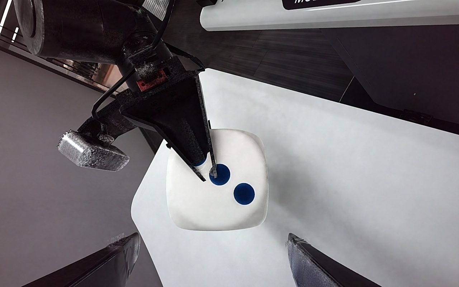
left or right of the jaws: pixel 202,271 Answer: Left.
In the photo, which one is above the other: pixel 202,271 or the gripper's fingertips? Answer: The gripper's fingertips.
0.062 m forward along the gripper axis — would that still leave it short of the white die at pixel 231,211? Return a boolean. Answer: False
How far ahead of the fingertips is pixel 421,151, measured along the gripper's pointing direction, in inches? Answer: 3.7 in.
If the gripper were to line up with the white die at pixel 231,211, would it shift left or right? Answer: Right.
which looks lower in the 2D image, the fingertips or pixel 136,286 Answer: Pixel 136,286.
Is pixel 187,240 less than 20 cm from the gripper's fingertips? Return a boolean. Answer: False
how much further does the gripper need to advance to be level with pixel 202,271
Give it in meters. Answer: 0.180 m.
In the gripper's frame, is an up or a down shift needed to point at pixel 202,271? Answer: Down.
